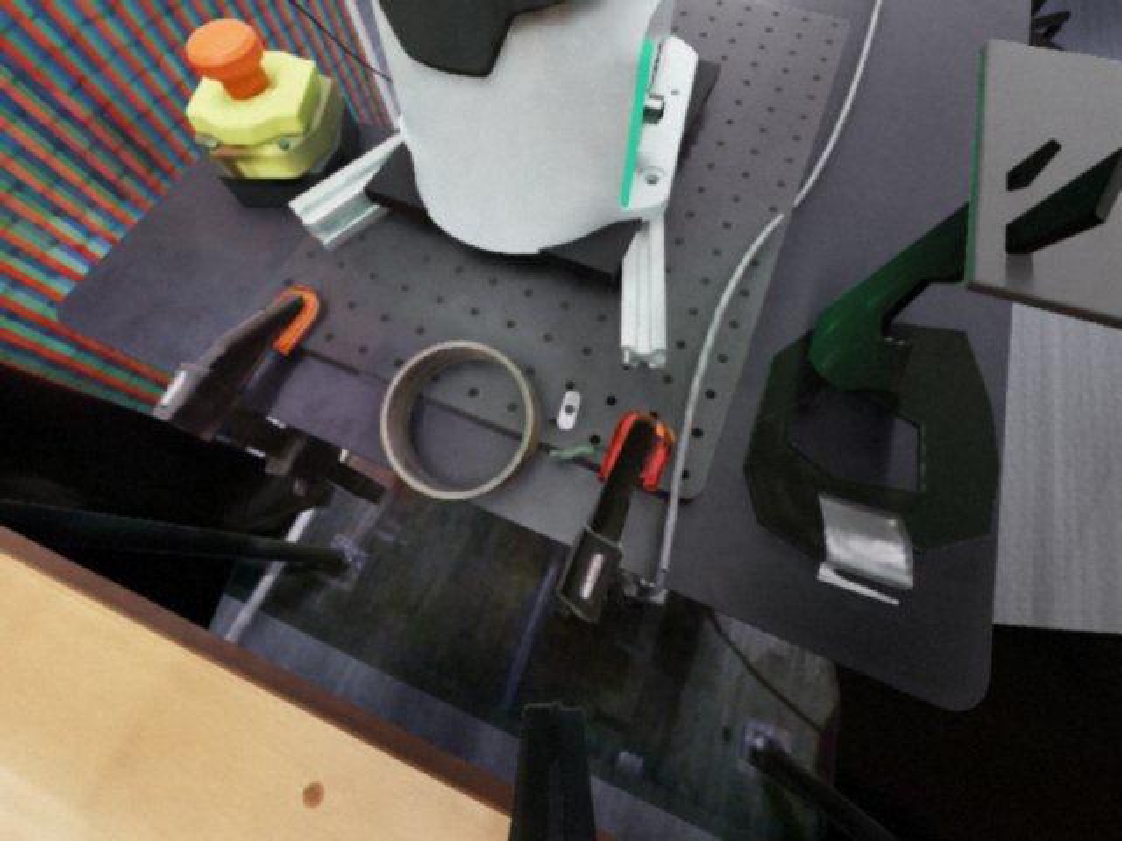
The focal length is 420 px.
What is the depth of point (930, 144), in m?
0.324
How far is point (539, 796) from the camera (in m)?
0.062
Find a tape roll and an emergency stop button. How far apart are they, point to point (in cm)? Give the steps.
Tape roll: at (402, 398), depth ≈ 23.2 cm
Emergency stop button: at (262, 155), depth ≈ 27.6 cm
Difference across the image ≈ 19.6 cm
Depth difference = 27.6 − 23.2 = 4.4 cm
Distance = √(difference across the image² + depth difference²) = √(19.6² + 4.4²) = 20.1 cm
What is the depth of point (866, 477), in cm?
23.3
